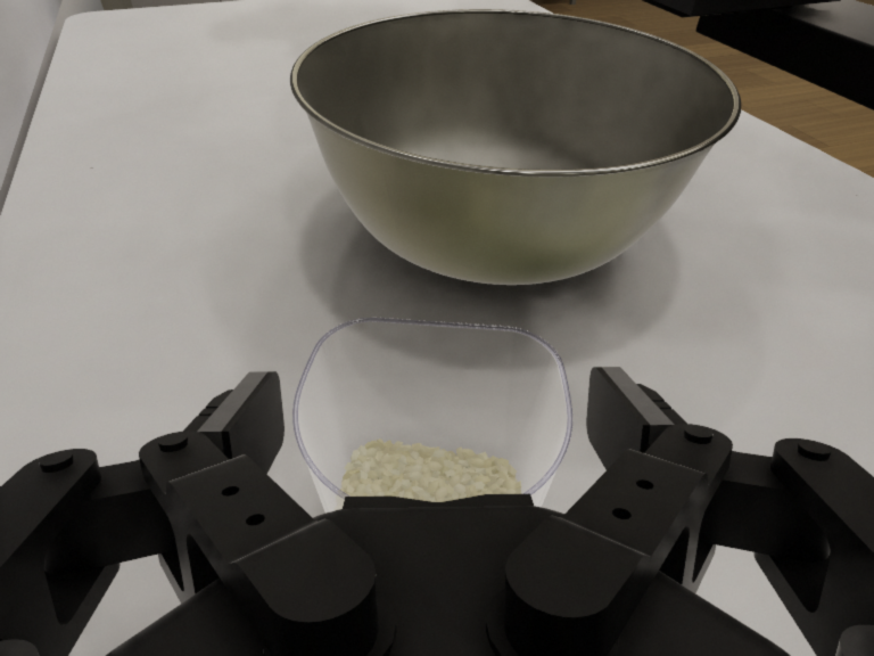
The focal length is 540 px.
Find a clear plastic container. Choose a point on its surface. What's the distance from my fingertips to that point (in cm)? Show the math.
Where the fingertips would meet: at (435, 392), depth ~ 15.5 cm
Clear plastic container: at (365, 376), depth ~ 17.0 cm
Forward = object depth - fingertip depth = 17.0 - 15.5 = 1.5 cm
Right of the fingertips ~ -2.2 cm
Down from the fingertips ~ -0.3 cm
Distance = sqrt(forward**2 + right**2 + down**2) = sqrt(1.5**2 + (-2.2)**2 + (-0.3)**2) = 2.7 cm
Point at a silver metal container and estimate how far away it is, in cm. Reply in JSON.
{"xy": [497, 100], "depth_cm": 37.3}
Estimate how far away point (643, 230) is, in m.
0.250
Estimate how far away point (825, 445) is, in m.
0.097
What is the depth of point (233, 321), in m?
0.268
